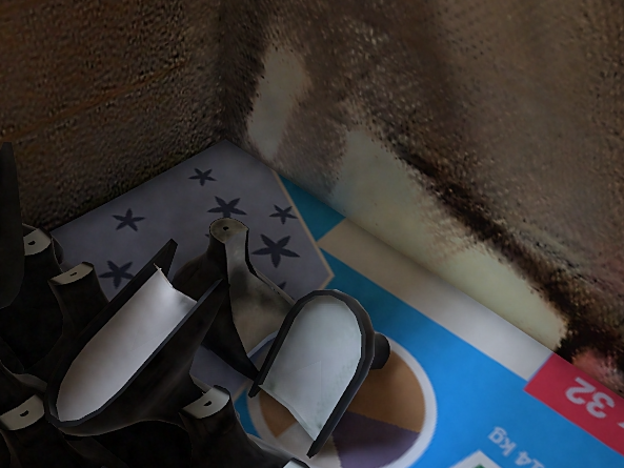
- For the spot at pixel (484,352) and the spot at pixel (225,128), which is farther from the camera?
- the spot at pixel (225,128)
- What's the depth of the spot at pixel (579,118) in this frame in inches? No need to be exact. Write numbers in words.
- twelve inches
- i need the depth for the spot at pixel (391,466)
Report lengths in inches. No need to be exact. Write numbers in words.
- thirteen inches
